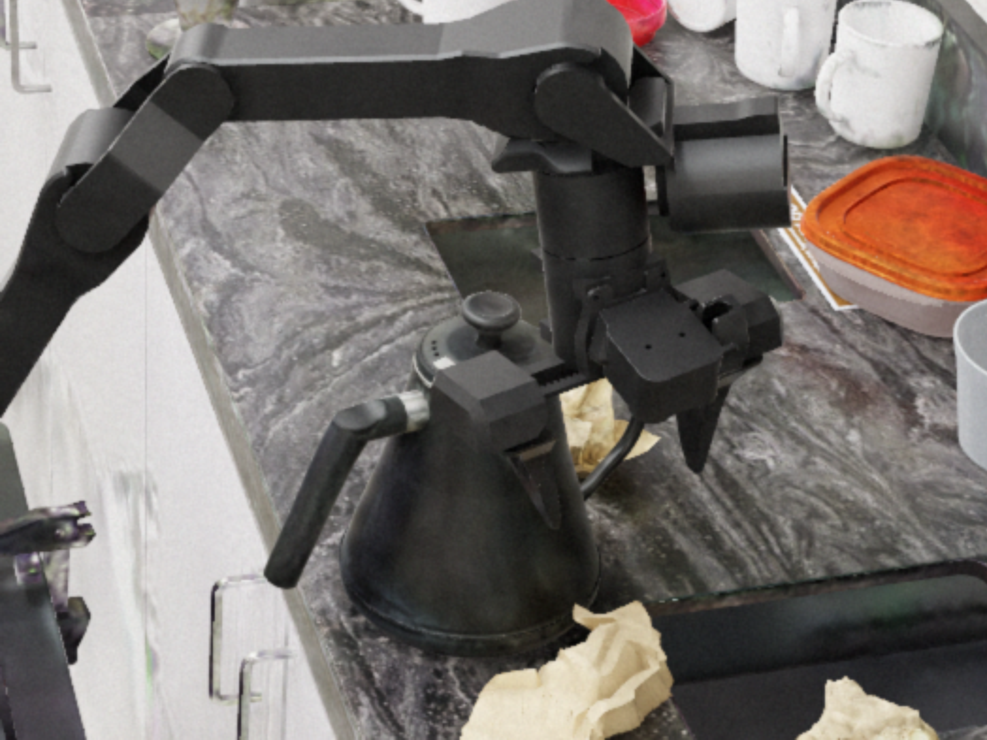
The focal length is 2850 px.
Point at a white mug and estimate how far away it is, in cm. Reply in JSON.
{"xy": [899, 36], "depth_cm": 217.8}
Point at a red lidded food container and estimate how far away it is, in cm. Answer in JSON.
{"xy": [891, 309], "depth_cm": 193.7}
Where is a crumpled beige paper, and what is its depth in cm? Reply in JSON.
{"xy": [596, 688], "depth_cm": 155.8}
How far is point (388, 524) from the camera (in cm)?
160.0
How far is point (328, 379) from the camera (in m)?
1.837
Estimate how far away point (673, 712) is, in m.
1.592
